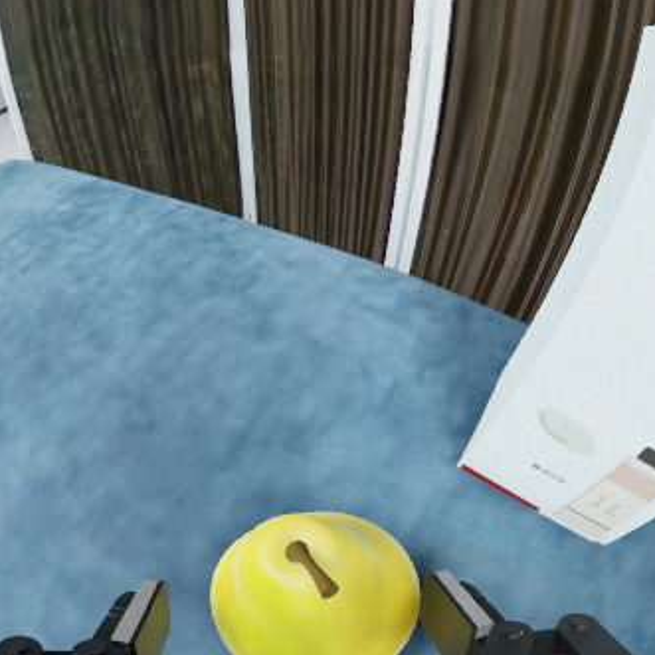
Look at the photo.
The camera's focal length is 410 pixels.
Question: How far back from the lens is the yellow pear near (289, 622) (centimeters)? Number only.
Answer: 9.0

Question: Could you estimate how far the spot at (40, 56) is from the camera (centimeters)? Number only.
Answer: 49.0

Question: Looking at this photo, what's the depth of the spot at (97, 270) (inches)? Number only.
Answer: 11.7

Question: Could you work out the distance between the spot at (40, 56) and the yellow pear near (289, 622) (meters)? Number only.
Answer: 0.843

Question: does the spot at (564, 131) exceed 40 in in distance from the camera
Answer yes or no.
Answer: No

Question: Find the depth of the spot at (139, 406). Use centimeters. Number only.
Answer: 21.5

